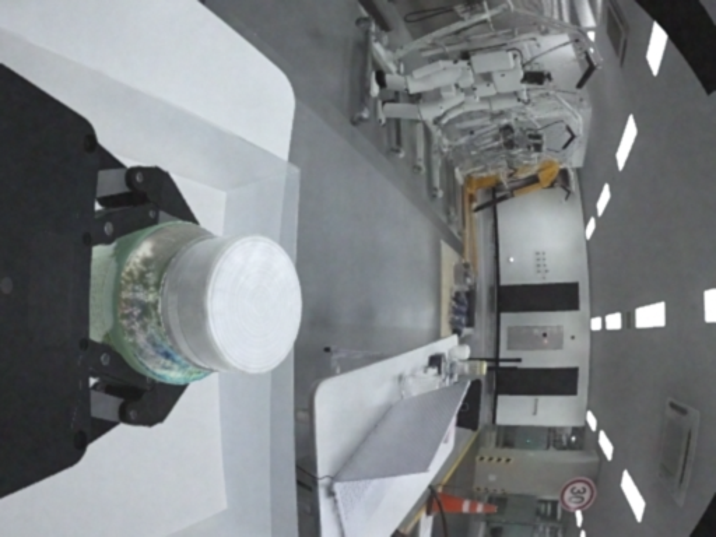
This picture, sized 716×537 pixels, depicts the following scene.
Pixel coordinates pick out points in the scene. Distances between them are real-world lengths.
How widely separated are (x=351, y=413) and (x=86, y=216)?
766 millimetres

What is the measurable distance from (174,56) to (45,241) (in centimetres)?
30.7

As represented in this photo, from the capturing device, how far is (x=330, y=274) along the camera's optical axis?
1.981 meters

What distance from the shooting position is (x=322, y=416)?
65.5cm

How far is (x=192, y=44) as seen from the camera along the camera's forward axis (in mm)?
285

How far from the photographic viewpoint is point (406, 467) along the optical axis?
0.578 meters

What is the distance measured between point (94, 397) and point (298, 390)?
66.43 inches

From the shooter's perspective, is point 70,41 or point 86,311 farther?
point 70,41

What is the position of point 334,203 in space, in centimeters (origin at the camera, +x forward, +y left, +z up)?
(205.3, 13.2, 37.2)

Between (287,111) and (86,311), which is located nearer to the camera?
(86,311)

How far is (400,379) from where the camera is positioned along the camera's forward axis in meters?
1.020

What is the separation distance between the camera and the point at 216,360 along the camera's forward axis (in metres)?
0.085

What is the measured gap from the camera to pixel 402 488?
3.334 feet

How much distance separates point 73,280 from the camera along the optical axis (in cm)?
6.2

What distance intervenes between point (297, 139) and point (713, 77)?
188.0 centimetres

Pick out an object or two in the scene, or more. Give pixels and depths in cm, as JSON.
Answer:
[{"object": "laptop", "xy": [357, 483], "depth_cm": 73.3}, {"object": "clear cylindrical container", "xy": [469, 367], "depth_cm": 153.5}]

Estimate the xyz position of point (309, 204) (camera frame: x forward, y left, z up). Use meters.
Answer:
(1.829, 0.247, 0.326)

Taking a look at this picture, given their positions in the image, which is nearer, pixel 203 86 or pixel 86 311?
pixel 86 311
